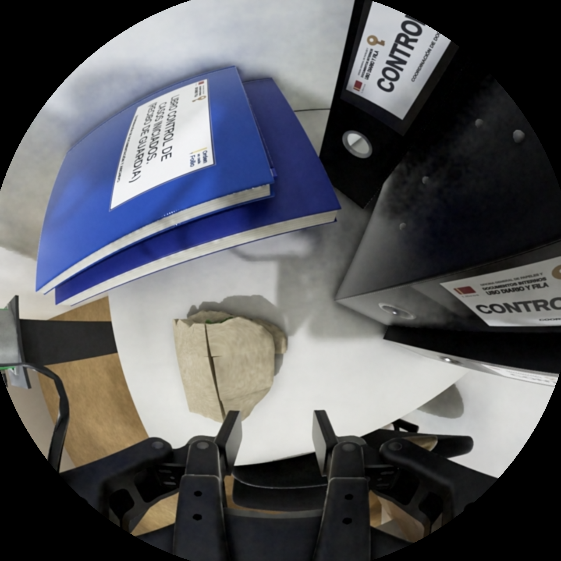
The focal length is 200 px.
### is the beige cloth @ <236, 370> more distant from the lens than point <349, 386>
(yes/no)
No

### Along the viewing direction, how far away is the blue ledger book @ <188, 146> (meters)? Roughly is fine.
0.12 meters

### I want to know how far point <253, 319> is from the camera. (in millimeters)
205 millimeters

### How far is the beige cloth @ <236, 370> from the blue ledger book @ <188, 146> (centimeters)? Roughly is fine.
19 centimeters

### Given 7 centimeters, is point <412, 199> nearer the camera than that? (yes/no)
No

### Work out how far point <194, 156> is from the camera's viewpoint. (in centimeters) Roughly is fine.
12 centimeters

